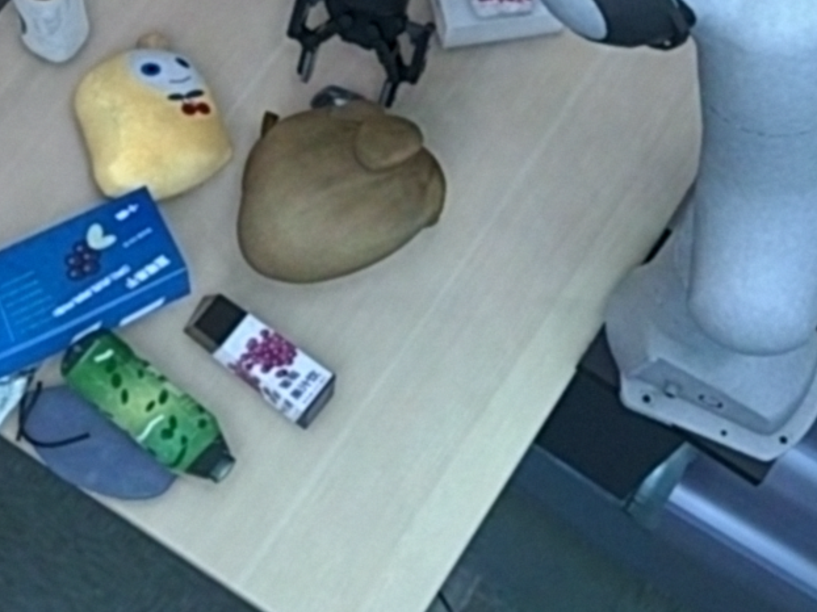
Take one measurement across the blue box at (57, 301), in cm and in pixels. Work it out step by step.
Real size ≈ 10.5 cm
Edges: (29, 237), (75, 340)
Apparent size = √((75 − 29)² + (340 − 237)²) = 113 px
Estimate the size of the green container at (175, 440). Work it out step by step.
Real size ≈ 17.3 cm
Edges: (73, 342), (216, 463)
Apparent size = √((216 − 73)² + (463 − 342)²) = 187 px
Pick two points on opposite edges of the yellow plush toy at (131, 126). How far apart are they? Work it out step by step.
Real size ≈ 13.3 cm
Edges: (88, 146), (211, 92)
Apparent size = √((211 − 88)² + (146 − 92)²) = 134 px
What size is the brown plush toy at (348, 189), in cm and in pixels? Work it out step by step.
Real size ≈ 19.0 cm
Edges: (240, 203), (445, 177)
Apparent size = √((445 − 240)² + (203 − 177)²) = 207 px
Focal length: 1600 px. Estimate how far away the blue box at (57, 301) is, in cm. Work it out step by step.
Distance from the camera = focal length × real size ÷ apparent size = 1600 × 10.5 ÷ 113 = 148.7 cm
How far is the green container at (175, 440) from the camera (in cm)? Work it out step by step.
Distance from the camera = focal length × real size ÷ apparent size = 1600 × 17.3 ÷ 187 = 148.0 cm
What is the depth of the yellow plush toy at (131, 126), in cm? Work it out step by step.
Distance from the camera = focal length × real size ÷ apparent size = 1600 × 13.3 ÷ 134 = 158.8 cm
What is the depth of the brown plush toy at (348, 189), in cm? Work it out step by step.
Distance from the camera = focal length × real size ÷ apparent size = 1600 × 19.0 ÷ 207 = 146.9 cm
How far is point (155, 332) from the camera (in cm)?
155.5
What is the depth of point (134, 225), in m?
1.498
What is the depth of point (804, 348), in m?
1.475
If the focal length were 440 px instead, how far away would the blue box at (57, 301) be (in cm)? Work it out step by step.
Distance from the camera = focal length × real size ÷ apparent size = 440 × 10.5 ÷ 113 = 40.9 cm
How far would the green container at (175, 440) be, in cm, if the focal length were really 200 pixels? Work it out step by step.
Distance from the camera = focal length × real size ÷ apparent size = 200 × 17.3 ÷ 187 = 18.5 cm
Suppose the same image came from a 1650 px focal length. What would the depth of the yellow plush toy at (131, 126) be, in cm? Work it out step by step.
Distance from the camera = focal length × real size ÷ apparent size = 1650 × 13.3 ÷ 134 = 163.8 cm
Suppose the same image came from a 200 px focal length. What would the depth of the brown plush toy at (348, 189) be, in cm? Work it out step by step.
Distance from the camera = focal length × real size ÷ apparent size = 200 × 19.0 ÷ 207 = 18.4 cm
